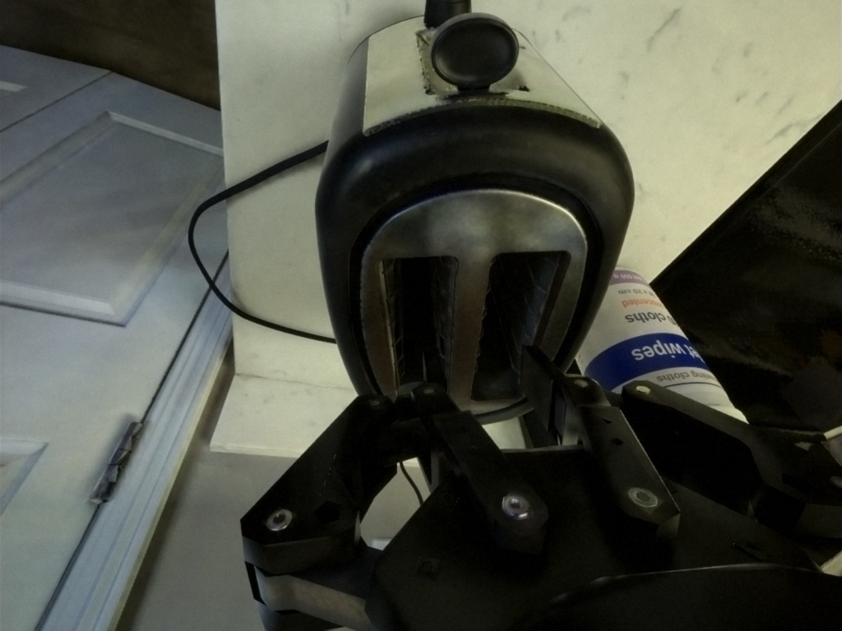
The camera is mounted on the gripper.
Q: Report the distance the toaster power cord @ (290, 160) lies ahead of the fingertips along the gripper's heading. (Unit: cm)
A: approx. 18.0 cm
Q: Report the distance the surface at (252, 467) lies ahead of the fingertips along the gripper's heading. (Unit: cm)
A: approx. 26.1 cm
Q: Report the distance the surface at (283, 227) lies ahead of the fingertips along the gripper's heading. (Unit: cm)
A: approx. 22.4 cm
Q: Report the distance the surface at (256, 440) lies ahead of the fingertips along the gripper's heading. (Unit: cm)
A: approx. 27.3 cm
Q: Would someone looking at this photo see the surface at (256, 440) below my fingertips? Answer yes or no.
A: yes
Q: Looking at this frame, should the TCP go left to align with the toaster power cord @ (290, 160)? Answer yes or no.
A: yes
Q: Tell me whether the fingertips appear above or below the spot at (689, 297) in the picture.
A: below
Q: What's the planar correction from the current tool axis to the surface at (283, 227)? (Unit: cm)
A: 15.8 cm to the left and 5.3 cm up
